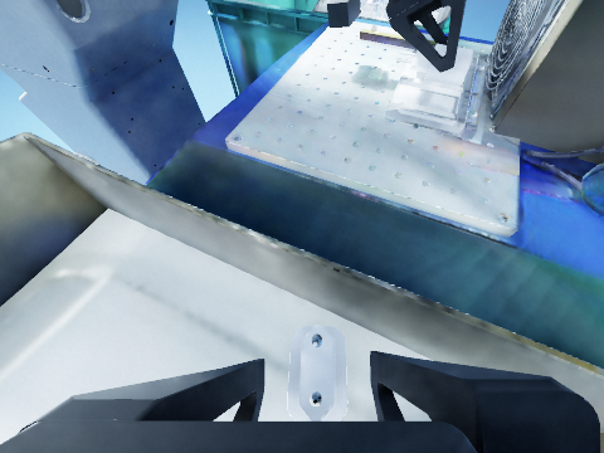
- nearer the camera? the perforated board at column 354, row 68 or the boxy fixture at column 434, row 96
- Should be the boxy fixture.
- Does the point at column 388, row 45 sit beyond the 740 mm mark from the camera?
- no
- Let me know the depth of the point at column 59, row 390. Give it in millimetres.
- The camera is 161 mm from the point at column 59, row 390.
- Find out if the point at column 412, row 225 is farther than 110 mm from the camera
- yes
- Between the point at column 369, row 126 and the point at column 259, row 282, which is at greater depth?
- the point at column 369, row 126
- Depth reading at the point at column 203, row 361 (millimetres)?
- That's 163 mm.
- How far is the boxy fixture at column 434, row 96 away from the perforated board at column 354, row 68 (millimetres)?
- About 114 mm apart.
